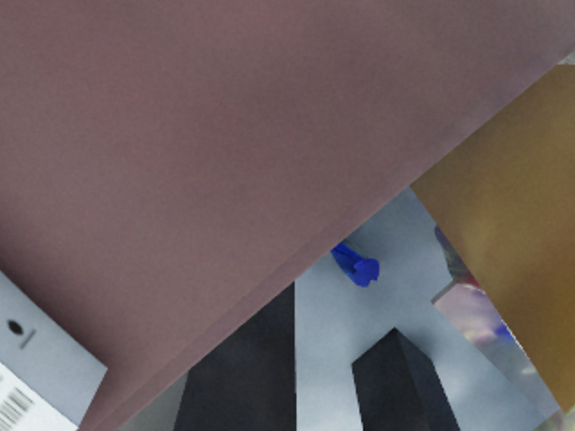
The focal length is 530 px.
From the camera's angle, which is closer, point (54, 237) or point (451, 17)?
point (451, 17)

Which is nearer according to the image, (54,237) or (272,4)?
(272,4)

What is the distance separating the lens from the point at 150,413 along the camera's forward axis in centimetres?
47.3

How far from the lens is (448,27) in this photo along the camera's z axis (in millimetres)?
142

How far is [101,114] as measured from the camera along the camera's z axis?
0.496 ft

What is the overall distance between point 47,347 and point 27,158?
0.202ft

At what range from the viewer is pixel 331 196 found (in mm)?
158

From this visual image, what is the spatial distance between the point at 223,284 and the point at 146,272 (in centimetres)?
2.6

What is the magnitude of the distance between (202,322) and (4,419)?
75 millimetres

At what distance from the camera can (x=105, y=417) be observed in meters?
0.184

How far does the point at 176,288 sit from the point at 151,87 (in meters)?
0.064

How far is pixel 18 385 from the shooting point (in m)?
0.140

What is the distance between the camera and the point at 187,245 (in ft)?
0.535

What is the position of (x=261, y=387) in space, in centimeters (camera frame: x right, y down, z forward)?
(-3.0, 18.3, 54.3)

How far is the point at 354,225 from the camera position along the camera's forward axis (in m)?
0.164

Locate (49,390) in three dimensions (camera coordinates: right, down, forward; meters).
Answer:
(-0.075, 0.052, 0.146)
